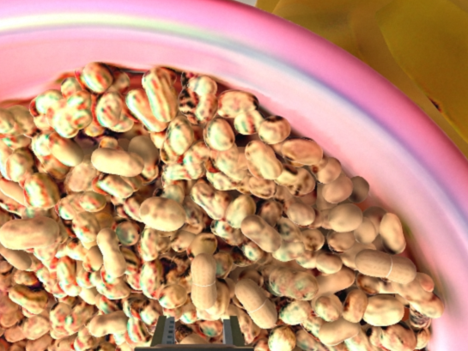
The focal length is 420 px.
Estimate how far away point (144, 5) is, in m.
0.157
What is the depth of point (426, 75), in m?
0.372
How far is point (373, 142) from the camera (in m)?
0.171
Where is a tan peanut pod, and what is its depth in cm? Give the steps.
Pixel: (200, 275)
Edge pixels: (203, 252), (203, 285)
Size in pixels = 285 - 252 = 33 px
Real size ≈ 1.7 cm
Depth = focal length * real size / size in pixels = 420 * 1.7 / 33 = 21.6 cm
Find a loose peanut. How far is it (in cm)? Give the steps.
Pixel: (130, 166)
Edge pixels: (91, 156), (144, 167)
Size in pixels = sqrt((144 - 91)^2 + (167 - 156)^2) = 54 px
Real size ≈ 2.7 cm
Depth = focal length * real size / size in pixels = 420 * 2.7 / 54 = 21.0 cm
